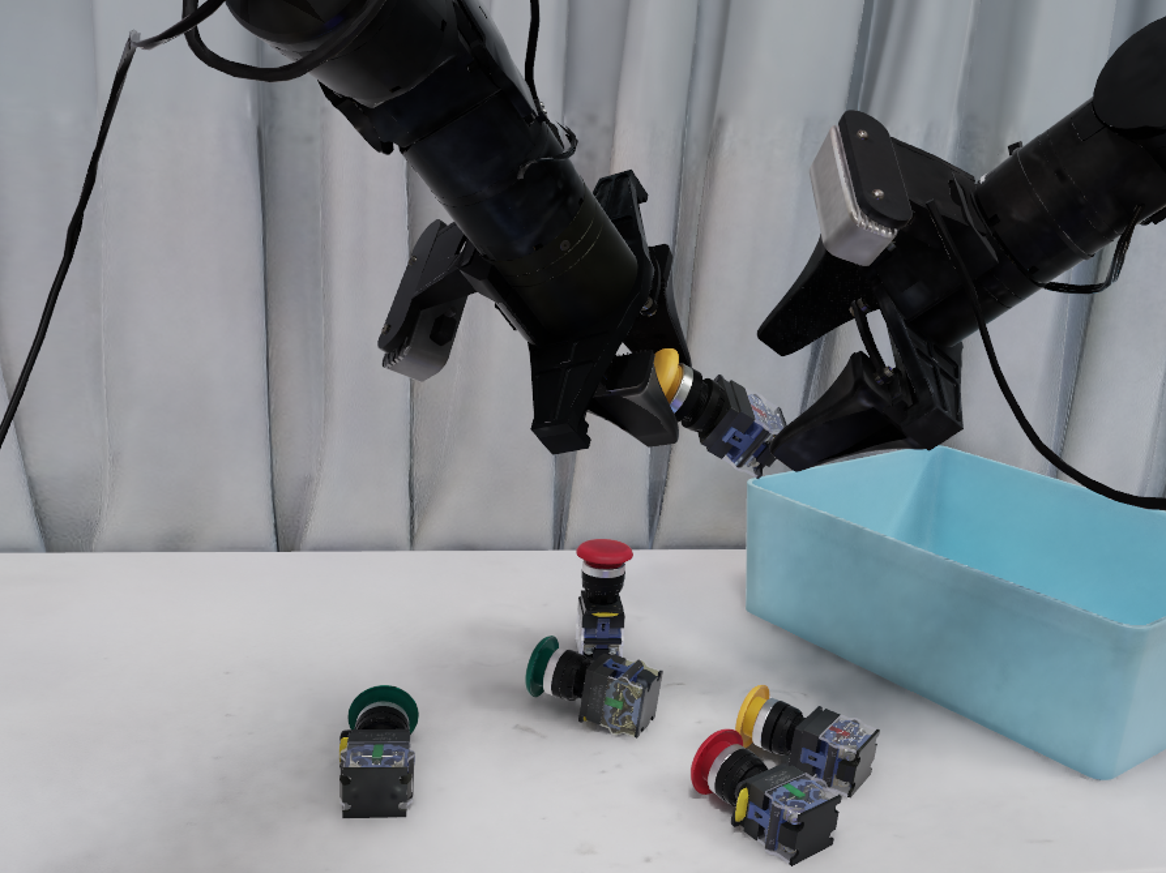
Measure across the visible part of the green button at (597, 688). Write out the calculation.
Physical size ≈ 8.1 cm
Endpoints: (526, 669), (656, 704)
Size in pixels = sqrt((656 - 526)^2 + (704 - 669)^2) = 135 px
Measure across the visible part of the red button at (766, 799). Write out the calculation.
Physical size ≈ 8.4 cm
Endpoints: (693, 758), (834, 838)
Size in pixels = sqrt((834 - 693)^2 + (838 - 758)^2) = 162 px
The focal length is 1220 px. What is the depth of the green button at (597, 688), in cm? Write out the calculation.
Distance from the camera = focal length * physical size / size in pixels = 1220 * 8.1 / 135 = 73.2 cm
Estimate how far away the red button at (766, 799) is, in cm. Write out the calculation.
Distance from the camera = focal length * physical size / size in pixels = 1220 * 8.4 / 162 = 63.3 cm
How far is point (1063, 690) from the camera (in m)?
0.718
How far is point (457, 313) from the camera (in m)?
0.588
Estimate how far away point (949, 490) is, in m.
1.041
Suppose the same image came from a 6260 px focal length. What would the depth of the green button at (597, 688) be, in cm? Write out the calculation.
Distance from the camera = focal length * physical size / size in pixels = 6260 * 8.1 / 135 = 375.6 cm
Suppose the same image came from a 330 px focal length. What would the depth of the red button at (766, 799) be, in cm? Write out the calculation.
Distance from the camera = focal length * physical size / size in pixels = 330 * 8.4 / 162 = 17.1 cm
